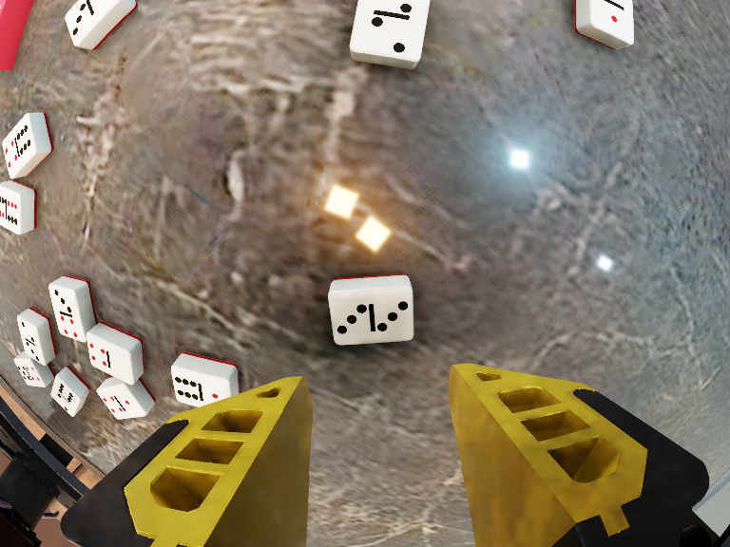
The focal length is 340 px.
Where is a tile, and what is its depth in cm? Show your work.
Location: (367, 305)
Edges: (329, 312), (413, 306)
Size in pixels = sqrt((413 - 329)^2 + (312 - 306)^2) = 84 px
Actual size: about 2.9 cm
Distance from the camera = focal length * actual size / size in pixels = 340 * 2.9 / 84 = 11.7 cm
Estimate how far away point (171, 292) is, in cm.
13.0
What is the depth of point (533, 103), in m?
0.103
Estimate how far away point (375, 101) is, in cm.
10.5
